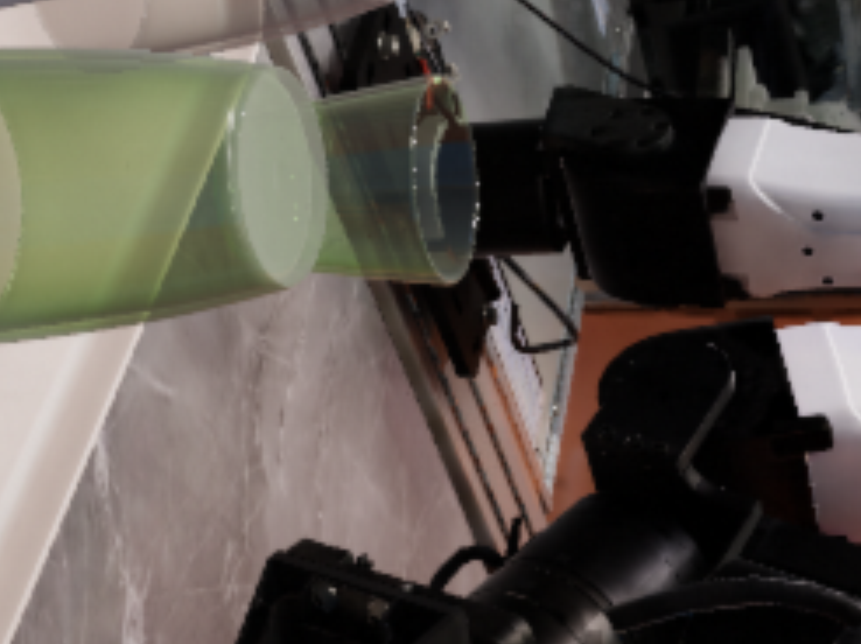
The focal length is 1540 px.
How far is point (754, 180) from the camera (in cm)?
62.0
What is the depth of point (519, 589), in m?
0.468
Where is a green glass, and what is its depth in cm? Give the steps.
Location: (99, 243)
Edge pixels: (79, 49), (91, 331)
Size in pixels = √((91 − 79)² + (331 − 49)²) = 282 px
True size ≈ 6.7 cm
Distance from the camera = focal length × true size / size in pixels = 1540 × 6.7 / 282 = 36.6 cm
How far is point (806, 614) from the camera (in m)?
0.447
